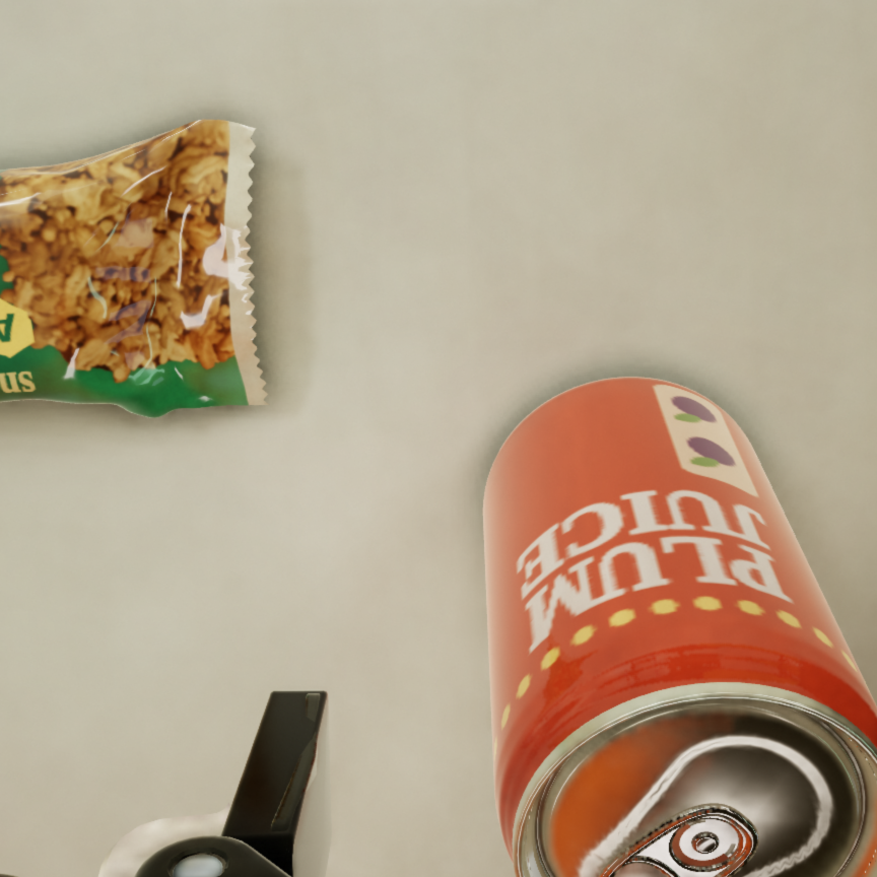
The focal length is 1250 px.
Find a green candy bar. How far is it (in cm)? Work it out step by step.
Location: (68, 263)
Edge pixels: (103, 153), (116, 404)
Span in the image = sqrt((116 - 103)^2 + (404 - 153)^2) = 251 px
Real span ≈ 4.5 cm
Distance from the camera = focal length * real span / span in the image = 1250 * 4.5 / 251 = 22.4 cm
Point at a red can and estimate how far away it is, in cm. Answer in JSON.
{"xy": [648, 704], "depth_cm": 15.8}
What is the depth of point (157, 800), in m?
0.30
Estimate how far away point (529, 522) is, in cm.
21.1
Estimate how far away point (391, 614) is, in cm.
27.5
